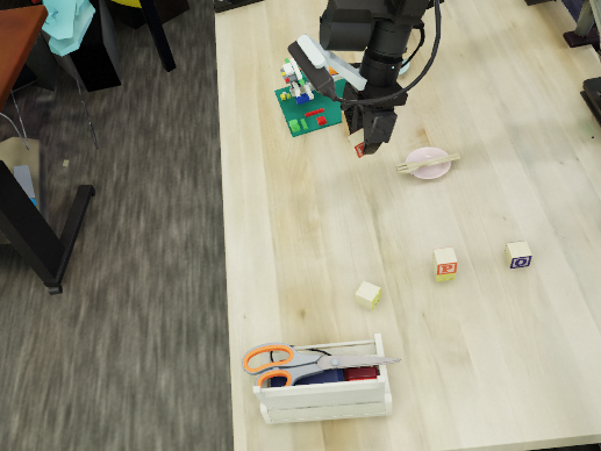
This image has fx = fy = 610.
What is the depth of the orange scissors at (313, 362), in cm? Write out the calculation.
Physical size ≈ 22.3 cm
Edge pixels: (243, 366), (398, 359)
Size in pixels = √((398 − 243)² + (366 − 359)²) = 155 px
Depth = focal length × physical size ÷ size in pixels = 610 × 22.3 ÷ 155 = 87.8 cm
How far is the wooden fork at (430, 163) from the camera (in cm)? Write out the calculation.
Physical size ≈ 11.3 cm
Edge pixels: (396, 169), (460, 158)
Size in pixels = √((460 − 396)² + (169 − 158)²) = 65 px
Depth = focal length × physical size ÷ size in pixels = 610 × 11.3 ÷ 65 = 106.0 cm
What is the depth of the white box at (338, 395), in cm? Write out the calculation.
Physical size ≈ 18.2 cm
Edge pixels: (260, 405), (389, 389)
Size in pixels = √((389 − 260)² + (405 − 389)²) = 130 px
Depth = focal length × physical size ÷ size in pixels = 610 × 18.2 ÷ 130 = 85.4 cm
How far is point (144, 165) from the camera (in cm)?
259.0
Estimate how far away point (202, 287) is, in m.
2.142
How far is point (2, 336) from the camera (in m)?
2.219
